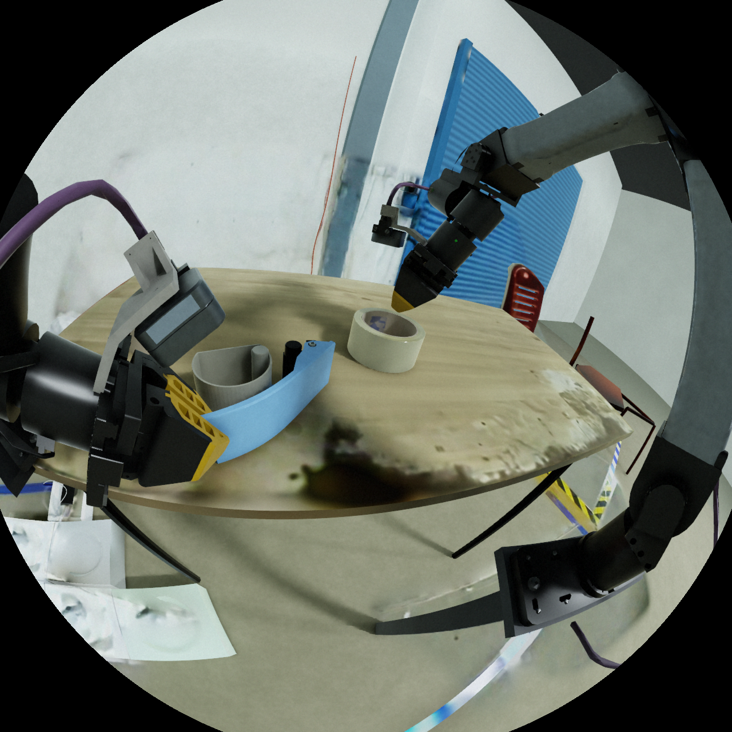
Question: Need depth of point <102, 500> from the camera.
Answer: I'd say 7.7 centimetres.

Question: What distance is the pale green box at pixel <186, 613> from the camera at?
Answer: Maybe 39.0 centimetres.

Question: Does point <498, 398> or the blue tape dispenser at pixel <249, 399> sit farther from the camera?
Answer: Point <498, 398>, it's more distant.

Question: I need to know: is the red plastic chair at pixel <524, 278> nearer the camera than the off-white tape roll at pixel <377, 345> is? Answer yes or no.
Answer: no

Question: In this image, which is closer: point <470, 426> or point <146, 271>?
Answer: It looks like point <146, 271> is nearer.

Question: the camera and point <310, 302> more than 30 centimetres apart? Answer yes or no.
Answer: yes

